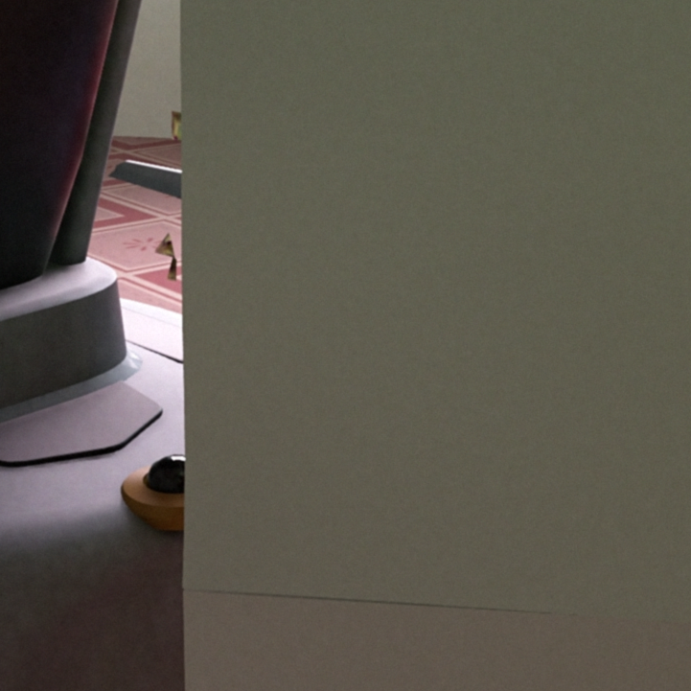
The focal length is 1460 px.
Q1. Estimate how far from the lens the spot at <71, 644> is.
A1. About 33.3 inches

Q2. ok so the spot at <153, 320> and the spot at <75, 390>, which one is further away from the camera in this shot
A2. The spot at <153, 320>

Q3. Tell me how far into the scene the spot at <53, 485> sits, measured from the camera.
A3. About 35.6 inches

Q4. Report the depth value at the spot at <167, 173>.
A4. About 44.8 inches

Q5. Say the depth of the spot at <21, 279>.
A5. About 40.6 inches

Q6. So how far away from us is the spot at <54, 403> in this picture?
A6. About 39.9 inches

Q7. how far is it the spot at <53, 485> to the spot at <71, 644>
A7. About 4.2 inches

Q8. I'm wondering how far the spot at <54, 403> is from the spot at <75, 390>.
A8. About 0.8 inches

